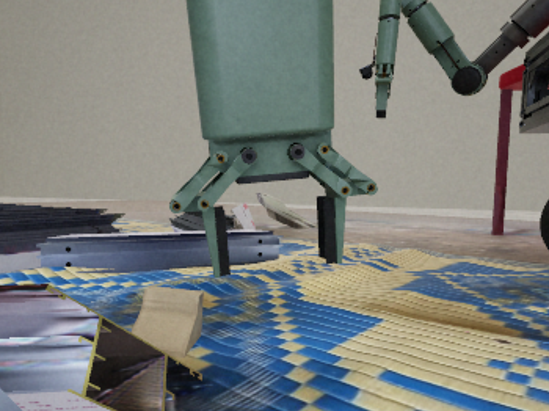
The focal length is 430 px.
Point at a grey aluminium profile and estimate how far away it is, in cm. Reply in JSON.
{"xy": [168, 247], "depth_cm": 66.6}
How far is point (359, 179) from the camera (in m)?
0.310
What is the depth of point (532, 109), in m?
0.683
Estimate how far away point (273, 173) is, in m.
0.306
